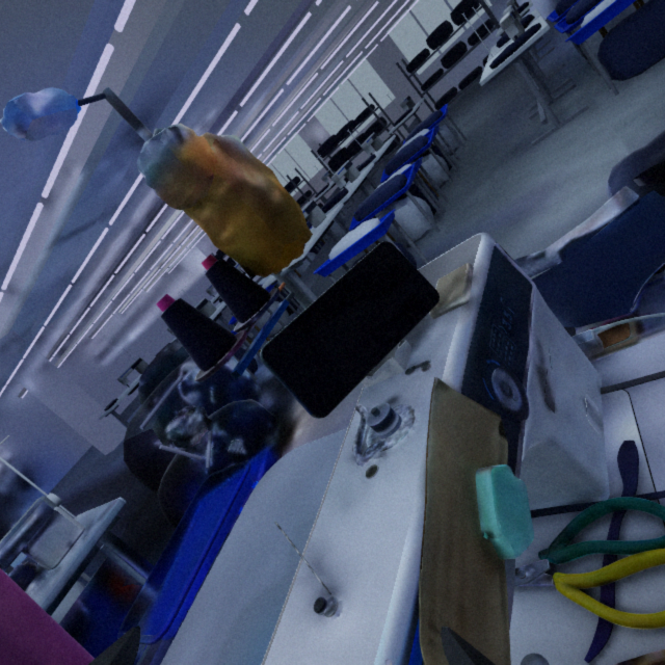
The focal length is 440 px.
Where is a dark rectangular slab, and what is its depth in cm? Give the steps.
Location: (319, 381)
Endpoints: (320, 296), (381, 360)
Apparent size = √((381 - 320)² + (360 - 296)²) = 88 px
Real size ≈ 7.4 cm
Distance = focal length × real size / apparent size = 440 × 7.4 / 88 = 37.0 cm
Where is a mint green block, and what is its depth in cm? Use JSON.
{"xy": [500, 529], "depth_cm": 24.8}
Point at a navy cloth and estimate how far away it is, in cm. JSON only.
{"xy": [607, 285], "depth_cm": 58.8}
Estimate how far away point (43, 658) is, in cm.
15.3
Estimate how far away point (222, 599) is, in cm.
77.4
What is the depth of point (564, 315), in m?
0.599
